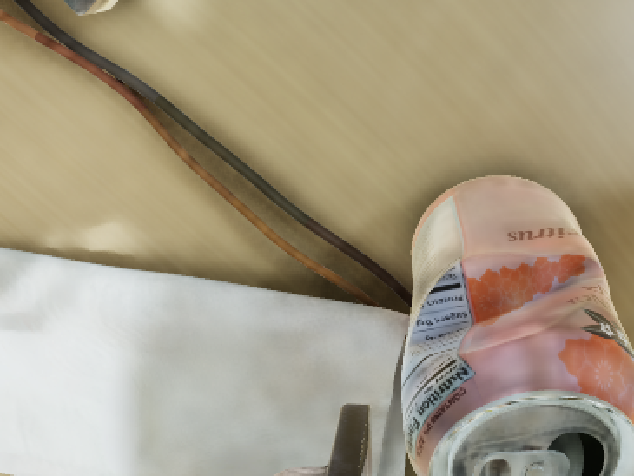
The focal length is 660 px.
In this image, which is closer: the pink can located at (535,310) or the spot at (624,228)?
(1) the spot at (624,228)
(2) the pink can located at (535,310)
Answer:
(2) the pink can located at (535,310)
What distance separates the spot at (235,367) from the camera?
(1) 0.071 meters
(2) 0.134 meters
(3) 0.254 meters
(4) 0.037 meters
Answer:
(3) 0.254 meters
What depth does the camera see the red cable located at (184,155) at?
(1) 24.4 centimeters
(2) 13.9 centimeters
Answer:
(1) 24.4 centimeters
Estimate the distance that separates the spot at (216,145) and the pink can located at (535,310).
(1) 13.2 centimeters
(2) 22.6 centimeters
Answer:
(1) 13.2 centimeters
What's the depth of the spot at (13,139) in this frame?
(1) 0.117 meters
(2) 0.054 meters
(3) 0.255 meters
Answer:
(3) 0.255 meters
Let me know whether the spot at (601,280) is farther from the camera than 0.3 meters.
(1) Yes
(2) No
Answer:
(2) No
